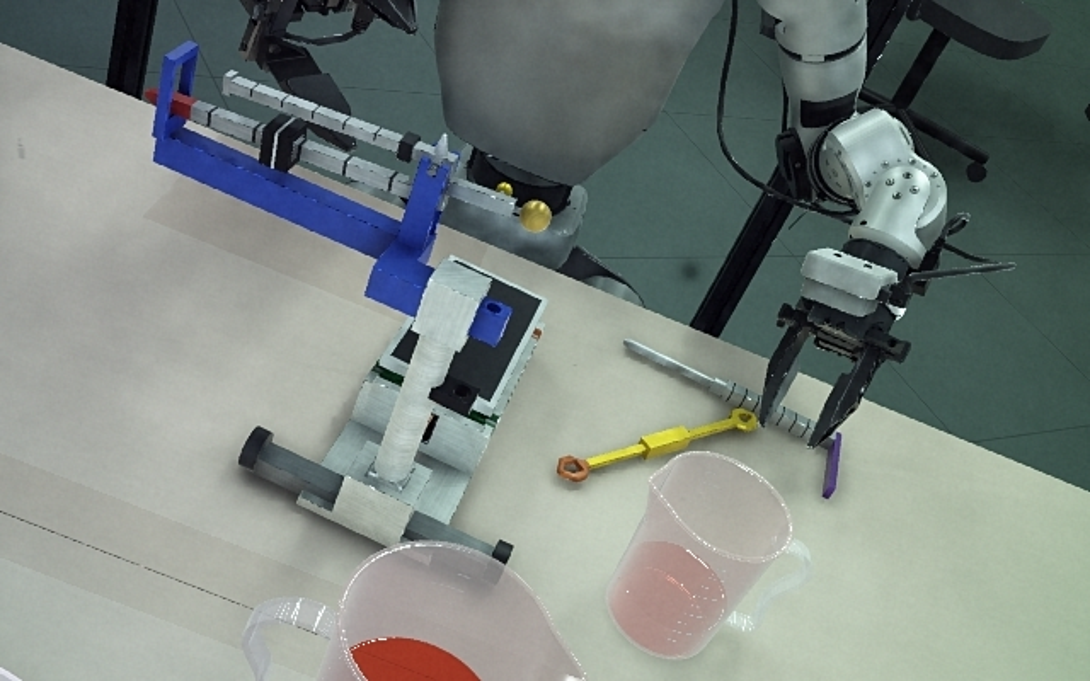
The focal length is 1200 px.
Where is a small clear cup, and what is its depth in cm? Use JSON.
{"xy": [676, 588], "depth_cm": 63.1}
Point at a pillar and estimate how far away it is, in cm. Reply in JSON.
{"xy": [438, 302], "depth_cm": 56.9}
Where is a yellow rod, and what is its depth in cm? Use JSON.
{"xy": [666, 440], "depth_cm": 79.9}
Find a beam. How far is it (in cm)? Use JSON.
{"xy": [501, 201], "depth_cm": 57.5}
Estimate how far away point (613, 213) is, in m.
2.633
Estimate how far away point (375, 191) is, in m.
1.086
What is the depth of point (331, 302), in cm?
80.5
